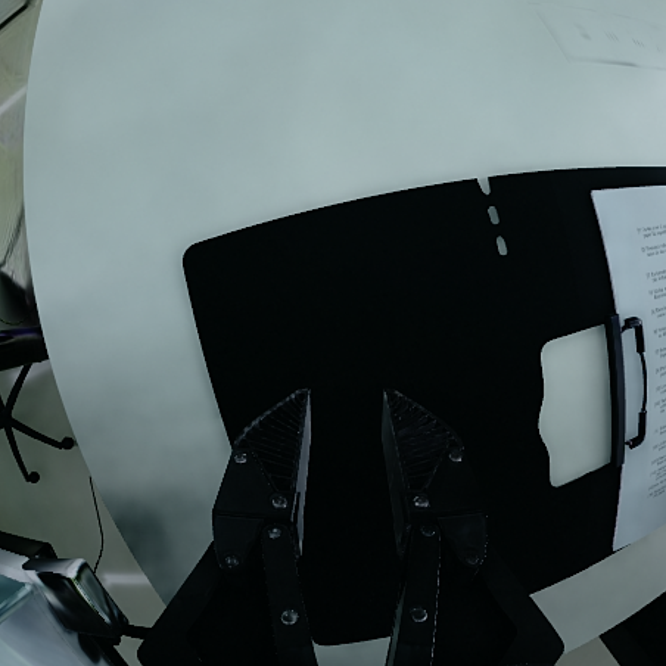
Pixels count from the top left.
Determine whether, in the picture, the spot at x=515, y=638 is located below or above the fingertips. Below
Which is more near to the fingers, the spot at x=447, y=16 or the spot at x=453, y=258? The spot at x=453, y=258
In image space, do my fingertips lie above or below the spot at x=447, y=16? Below
